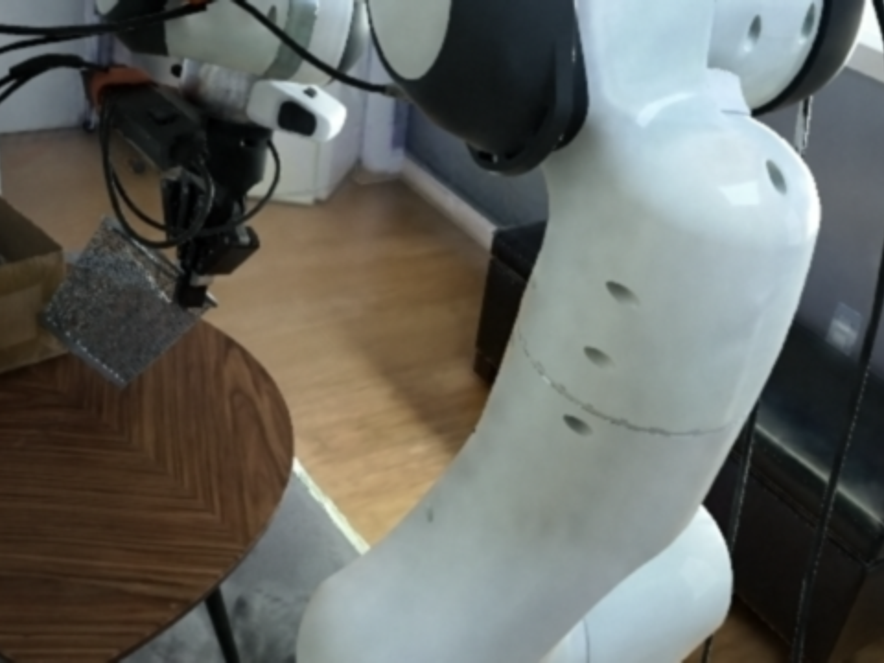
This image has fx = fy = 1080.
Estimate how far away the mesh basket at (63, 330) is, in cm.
89.7
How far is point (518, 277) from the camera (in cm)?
260.7
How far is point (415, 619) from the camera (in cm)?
49.4
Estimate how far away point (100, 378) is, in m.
0.98
